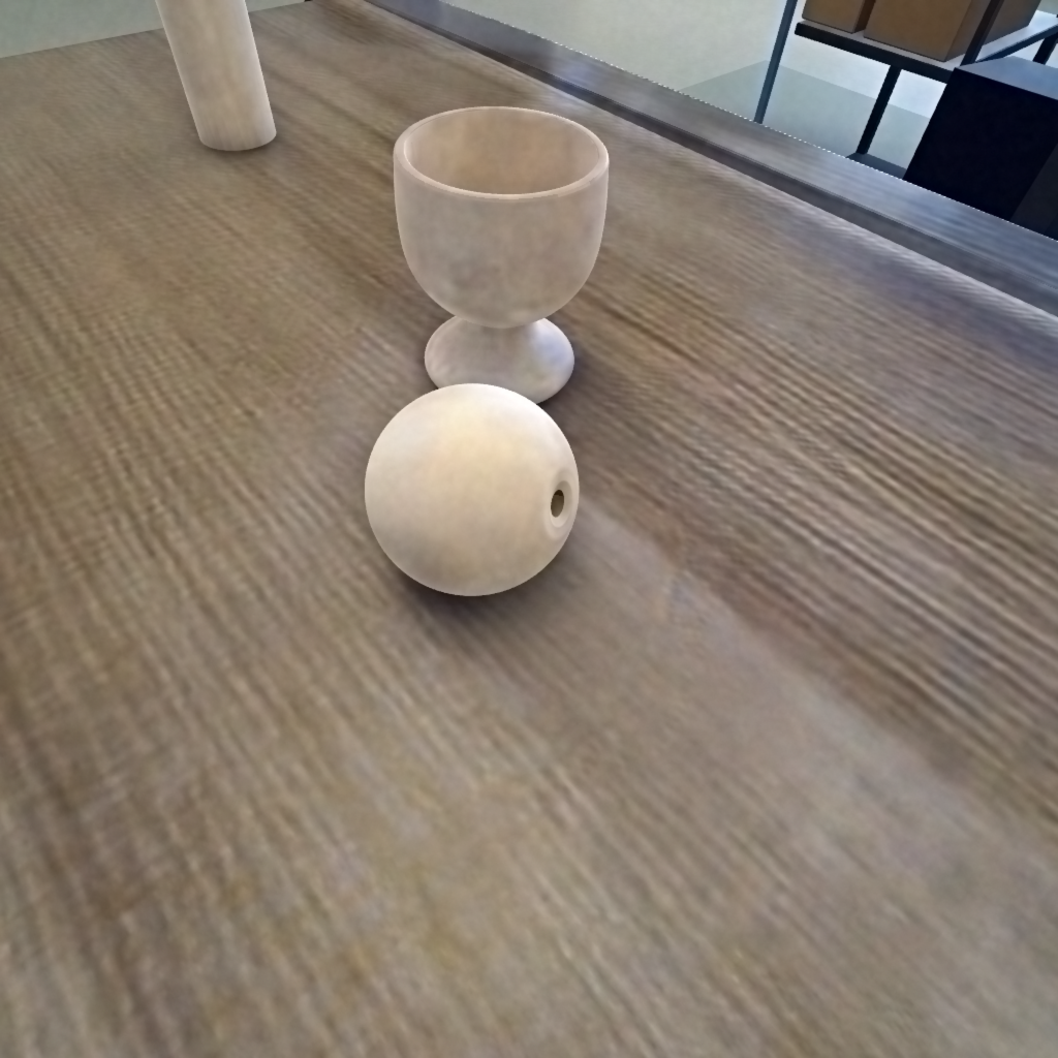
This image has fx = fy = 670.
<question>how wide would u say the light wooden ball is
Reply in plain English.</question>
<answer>Roughly 40 mm.</answer>
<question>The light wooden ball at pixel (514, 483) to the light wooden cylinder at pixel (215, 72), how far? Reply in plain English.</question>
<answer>About 236 mm.</answer>
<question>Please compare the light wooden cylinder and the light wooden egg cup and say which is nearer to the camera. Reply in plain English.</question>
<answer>The light wooden egg cup is the nearer one.</answer>
